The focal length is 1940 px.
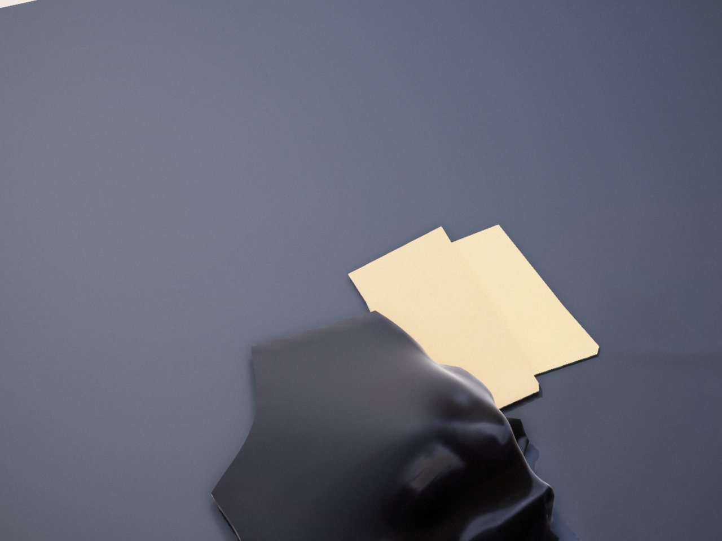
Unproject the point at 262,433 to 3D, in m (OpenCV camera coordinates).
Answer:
(-0.090, 0.148, 1.751)

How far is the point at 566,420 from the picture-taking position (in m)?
1.789

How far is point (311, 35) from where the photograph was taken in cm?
211.6

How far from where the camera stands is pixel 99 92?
2.084m

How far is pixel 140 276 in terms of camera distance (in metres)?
1.926

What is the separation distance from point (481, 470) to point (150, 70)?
0.664 metres

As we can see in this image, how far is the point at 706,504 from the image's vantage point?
172.5cm

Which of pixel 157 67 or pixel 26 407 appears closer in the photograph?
pixel 26 407

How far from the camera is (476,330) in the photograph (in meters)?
1.853

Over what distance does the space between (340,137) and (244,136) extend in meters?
0.101

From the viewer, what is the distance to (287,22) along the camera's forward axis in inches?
83.89

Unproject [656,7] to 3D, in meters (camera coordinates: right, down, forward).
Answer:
(0.322, -0.287, 2.109)

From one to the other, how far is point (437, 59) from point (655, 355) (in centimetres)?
44.5

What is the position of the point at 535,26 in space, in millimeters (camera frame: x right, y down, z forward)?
(190, -265, 2103)

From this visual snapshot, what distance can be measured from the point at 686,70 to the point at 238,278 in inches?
20.92

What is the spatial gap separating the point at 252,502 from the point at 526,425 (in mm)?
266

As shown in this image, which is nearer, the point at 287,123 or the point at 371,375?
the point at 371,375

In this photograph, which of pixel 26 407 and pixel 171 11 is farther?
pixel 171 11

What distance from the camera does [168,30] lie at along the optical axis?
7.007ft

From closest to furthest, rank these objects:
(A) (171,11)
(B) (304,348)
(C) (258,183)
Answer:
(B) (304,348), (C) (258,183), (A) (171,11)

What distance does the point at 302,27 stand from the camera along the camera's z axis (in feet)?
6.970

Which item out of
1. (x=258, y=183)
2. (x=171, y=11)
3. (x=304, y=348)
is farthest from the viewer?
(x=171, y=11)
